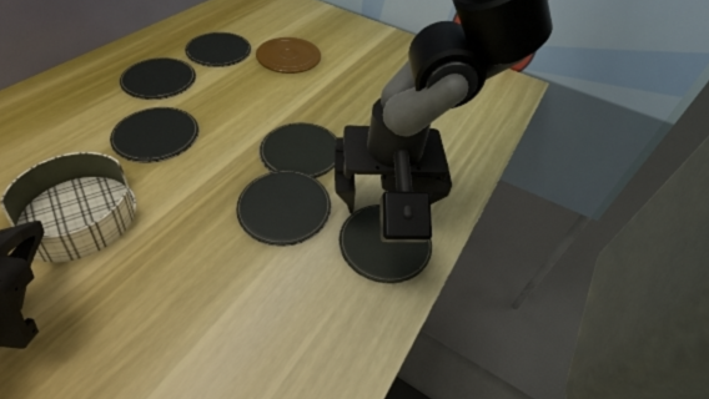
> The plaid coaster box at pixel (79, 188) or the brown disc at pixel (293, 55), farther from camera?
the brown disc
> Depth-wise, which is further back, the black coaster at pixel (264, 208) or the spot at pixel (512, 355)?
the spot at pixel (512, 355)
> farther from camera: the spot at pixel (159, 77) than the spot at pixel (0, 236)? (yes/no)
yes
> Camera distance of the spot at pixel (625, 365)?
24.0 centimeters
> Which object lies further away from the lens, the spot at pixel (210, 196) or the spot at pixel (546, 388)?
the spot at pixel (546, 388)
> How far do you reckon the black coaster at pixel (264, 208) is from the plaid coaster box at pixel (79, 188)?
20.7 centimeters
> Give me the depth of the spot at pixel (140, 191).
49.0 centimeters
